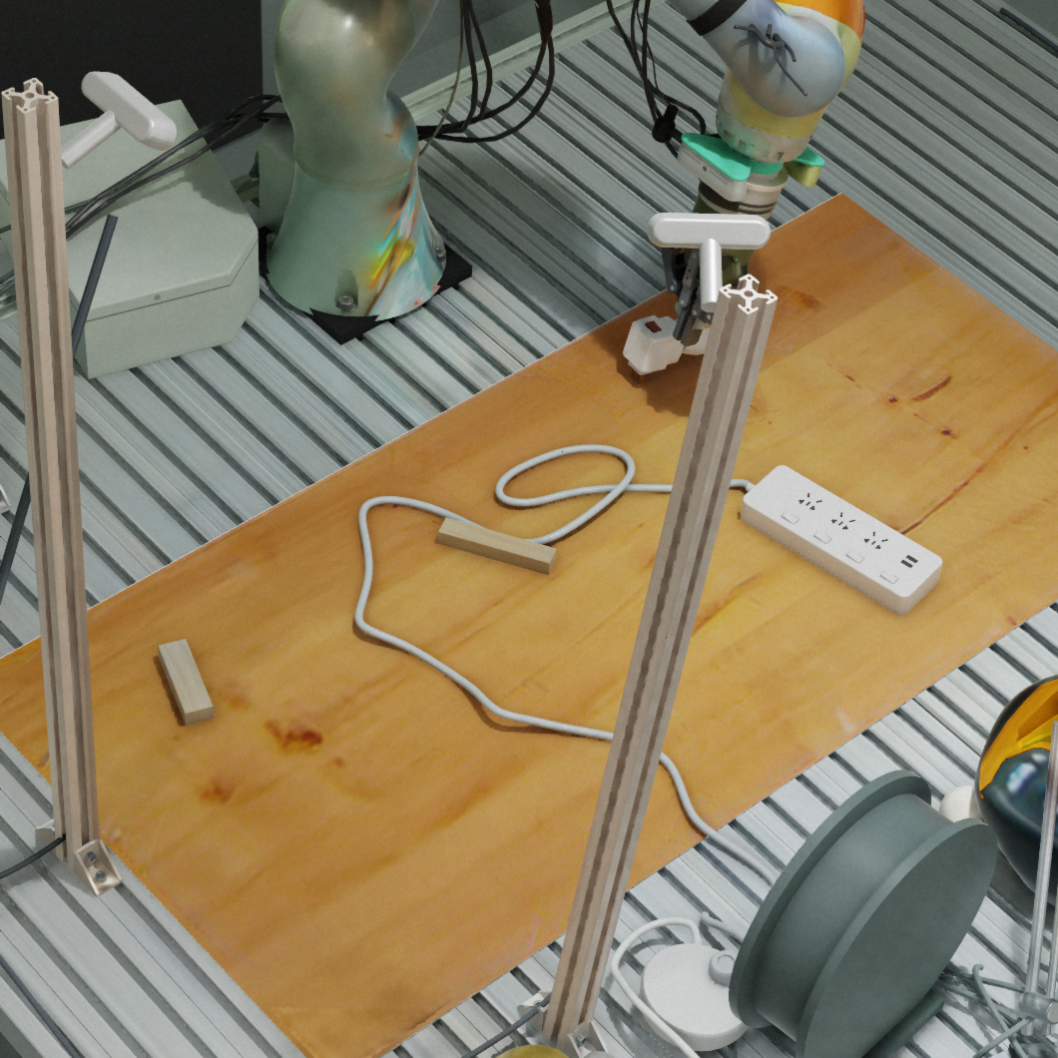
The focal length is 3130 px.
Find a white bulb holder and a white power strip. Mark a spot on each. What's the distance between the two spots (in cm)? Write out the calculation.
White bulb holder: pixel (658, 341), depth: about 333.7 cm
White power strip: pixel (793, 498), depth: about 323.4 cm
Difference across the image: about 21.6 cm
Depth difference = 333.7 - 323.4 = 10.3 cm
Total distance = sqrt(difference across the image^2 + depth difference^2) = sqrt(21.6^2 + 10.3^2) = 23.9 cm
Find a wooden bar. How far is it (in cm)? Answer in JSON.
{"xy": [182, 672], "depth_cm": 302.7}
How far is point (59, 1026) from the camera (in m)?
2.754
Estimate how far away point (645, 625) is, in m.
2.387
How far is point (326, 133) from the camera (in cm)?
324.3
